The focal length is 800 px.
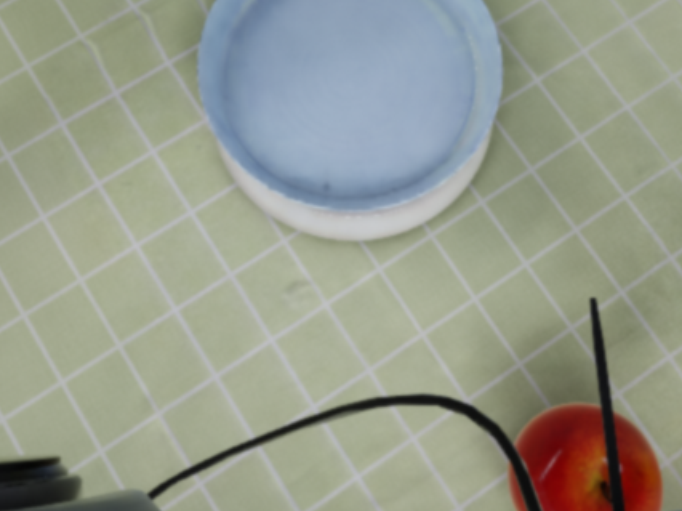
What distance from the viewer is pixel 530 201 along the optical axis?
0.506 metres

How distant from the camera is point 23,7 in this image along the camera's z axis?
0.525 m

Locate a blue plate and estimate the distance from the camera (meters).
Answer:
(388, 64), 0.495 meters

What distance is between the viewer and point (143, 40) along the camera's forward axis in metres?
0.522

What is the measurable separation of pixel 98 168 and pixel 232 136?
3.67 inches

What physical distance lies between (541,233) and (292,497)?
220mm

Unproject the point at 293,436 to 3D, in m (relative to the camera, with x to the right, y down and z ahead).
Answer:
(-0.028, 0.106, 0.479)

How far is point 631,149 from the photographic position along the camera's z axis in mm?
513

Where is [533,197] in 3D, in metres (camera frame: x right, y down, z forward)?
(0.123, -0.037, 0.506)

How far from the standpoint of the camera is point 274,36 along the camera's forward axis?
498 mm

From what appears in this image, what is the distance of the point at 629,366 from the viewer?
48.8cm

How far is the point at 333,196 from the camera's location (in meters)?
0.479

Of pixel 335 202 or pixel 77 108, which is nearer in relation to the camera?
pixel 335 202

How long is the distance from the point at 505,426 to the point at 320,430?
0.109 metres

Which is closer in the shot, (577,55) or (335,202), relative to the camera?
(335,202)

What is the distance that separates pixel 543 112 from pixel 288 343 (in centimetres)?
22.1

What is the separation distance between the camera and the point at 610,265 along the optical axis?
0.498 meters
